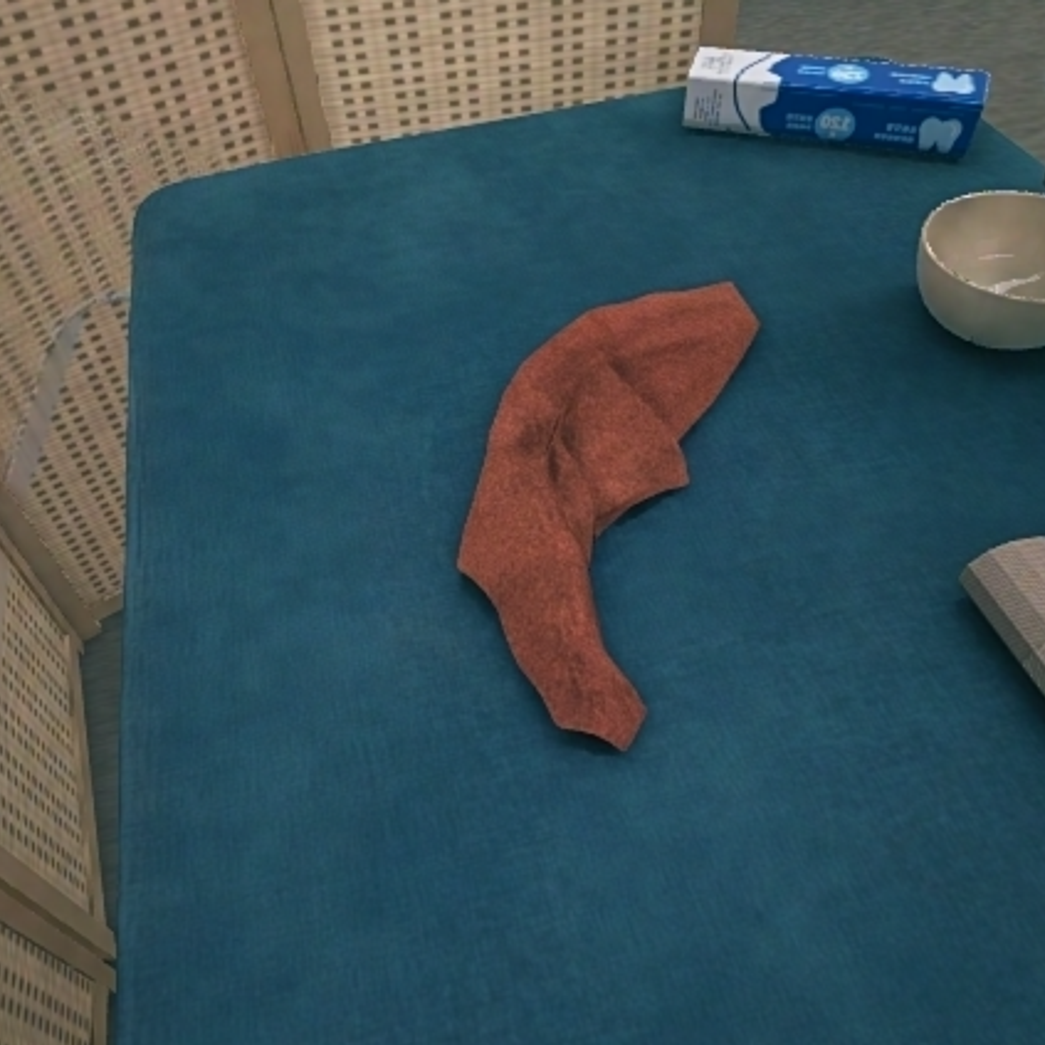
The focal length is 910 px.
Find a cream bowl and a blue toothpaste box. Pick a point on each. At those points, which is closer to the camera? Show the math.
Cream bowl: pixel (991, 270), depth ≈ 60.4 cm
Blue toothpaste box: pixel (858, 92), depth ≈ 70.5 cm
Depths: 60.4 < 70.5
Closer: cream bowl
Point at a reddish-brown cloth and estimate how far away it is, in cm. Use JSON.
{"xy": [601, 386], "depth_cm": 55.2}
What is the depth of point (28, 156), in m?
0.930
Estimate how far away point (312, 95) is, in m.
1.028
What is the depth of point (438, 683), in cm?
45.5
